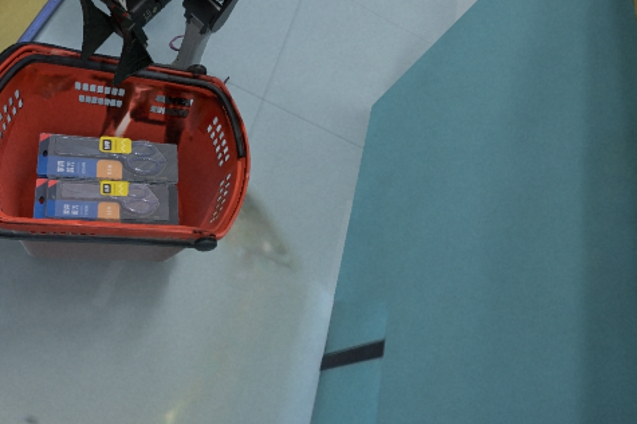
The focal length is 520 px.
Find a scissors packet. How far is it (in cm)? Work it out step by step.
Position in the image: (121, 161)
Opposite edges: (107, 178), (109, 137)
Apparent size = sqrt((109 - 107)**2 + (178 - 137)**2) = 41 px
Real size ~ 9.4 cm
Distance from the camera = focal length * real size / apparent size = 520 * 9.4 / 41 = 119.2 cm
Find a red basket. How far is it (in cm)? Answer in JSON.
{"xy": [199, 163], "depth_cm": 121.3}
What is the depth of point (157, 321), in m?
1.22
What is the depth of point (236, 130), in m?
1.05
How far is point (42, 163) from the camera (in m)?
1.06
